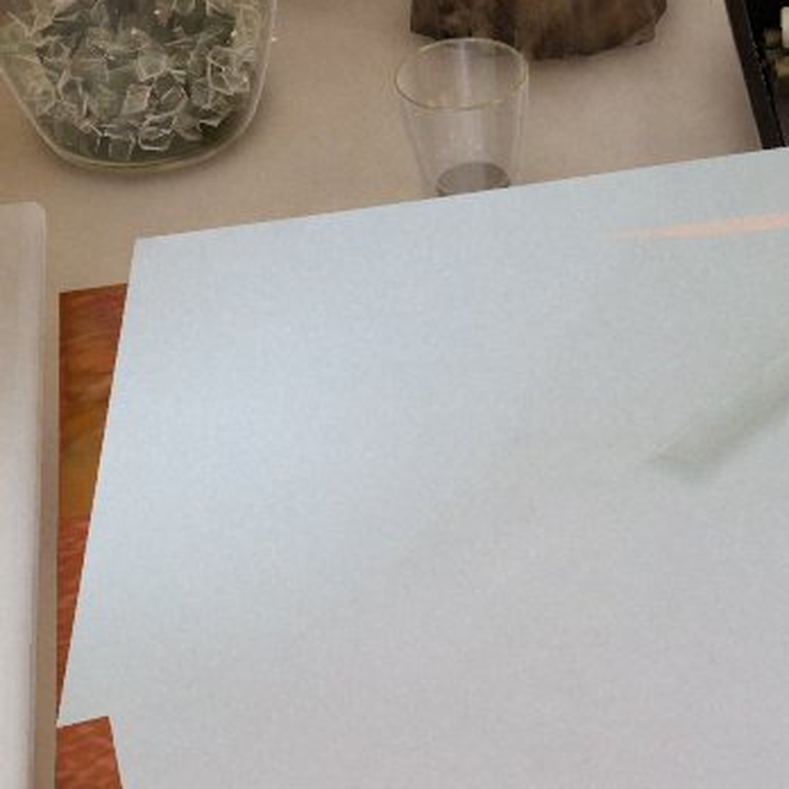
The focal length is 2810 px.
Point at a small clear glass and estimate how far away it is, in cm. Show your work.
Location: (470, 146)
Opposite edges: (403, 124), (527, 106)
Size in the image = sqrt((527 - 403)^2 + (124 - 106)^2) = 125 px
Real size ≈ 4.7 cm
Distance from the camera = focal length * real size / size in the image = 2810 * 4.7 / 125 = 105.7 cm
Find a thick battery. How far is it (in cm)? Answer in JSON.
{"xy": [783, 73], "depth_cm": 114.0}
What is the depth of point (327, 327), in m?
0.830
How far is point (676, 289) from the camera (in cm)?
82.0
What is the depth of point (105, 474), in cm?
78.8
